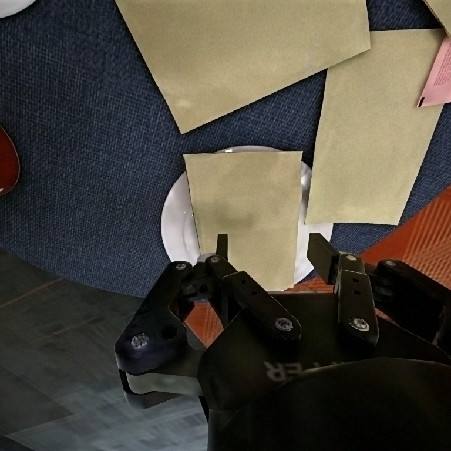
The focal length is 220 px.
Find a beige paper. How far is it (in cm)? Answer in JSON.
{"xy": [376, 181], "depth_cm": 21.8}
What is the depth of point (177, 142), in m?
0.205
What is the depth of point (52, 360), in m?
1.476
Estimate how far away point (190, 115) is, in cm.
19.1
